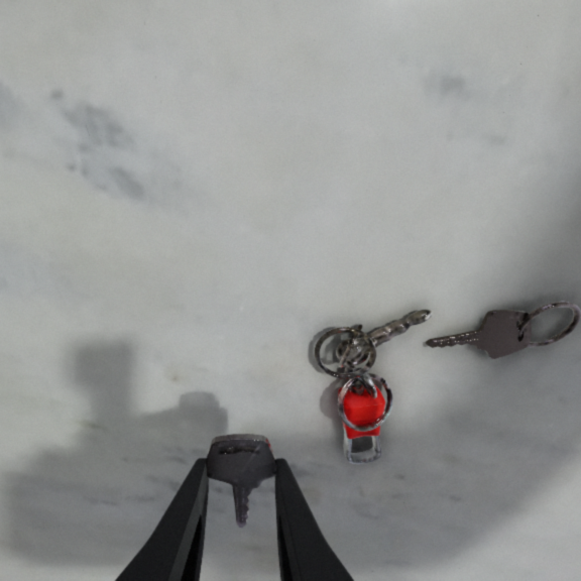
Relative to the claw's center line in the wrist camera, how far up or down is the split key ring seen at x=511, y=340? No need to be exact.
up: 2 centimeters
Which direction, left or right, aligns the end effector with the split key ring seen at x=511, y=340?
right
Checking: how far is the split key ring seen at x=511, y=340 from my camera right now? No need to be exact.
14 centimeters
